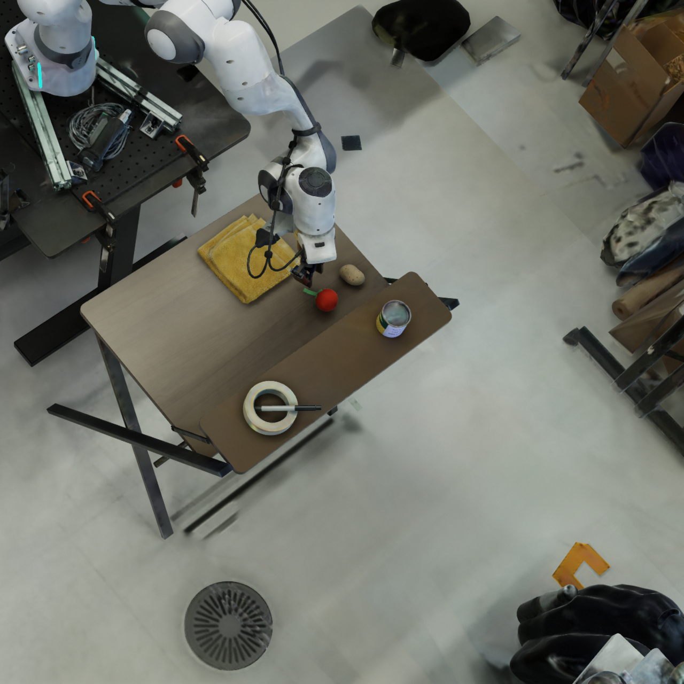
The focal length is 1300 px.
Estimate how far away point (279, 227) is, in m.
2.79
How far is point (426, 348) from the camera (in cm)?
383.4
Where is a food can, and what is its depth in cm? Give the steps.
Location: (386, 323)
Edge pixels: (382, 334), (403, 303)
Size in pixels = √((403 - 382)² + (334 - 303)²) = 37 px
Physical size ≈ 8.4 cm
Depth = focal length · physical size / size in pixels = 1300 · 8.4 / 37 = 295.1 cm
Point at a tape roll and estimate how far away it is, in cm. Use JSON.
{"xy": [257, 388], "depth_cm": 272.4}
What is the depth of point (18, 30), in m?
2.91
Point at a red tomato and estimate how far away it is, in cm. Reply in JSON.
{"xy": [328, 296], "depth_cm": 297.1}
